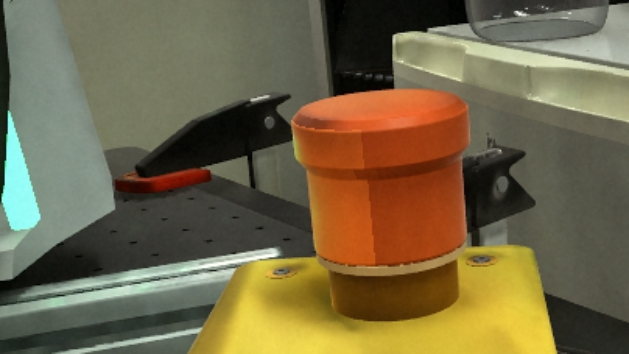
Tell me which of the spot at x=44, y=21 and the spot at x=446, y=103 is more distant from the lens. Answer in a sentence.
Of the spot at x=44, y=21 and the spot at x=446, y=103, the one farther from the camera is the spot at x=44, y=21.
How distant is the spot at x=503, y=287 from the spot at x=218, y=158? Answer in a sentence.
The real-world distance between the spot at x=218, y=158 and the spot at x=503, y=287 is approximately 37 centimeters.
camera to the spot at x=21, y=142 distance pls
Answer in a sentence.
From the viewpoint of this photo, the spot at x=21, y=142 is 38 centimeters away.
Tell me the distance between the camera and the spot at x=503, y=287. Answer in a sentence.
The camera depth at the spot at x=503, y=287 is 26 centimeters.
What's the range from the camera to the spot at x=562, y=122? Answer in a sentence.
The range from the camera to the spot at x=562, y=122 is 77 centimeters.
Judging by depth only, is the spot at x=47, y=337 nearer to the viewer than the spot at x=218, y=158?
yes
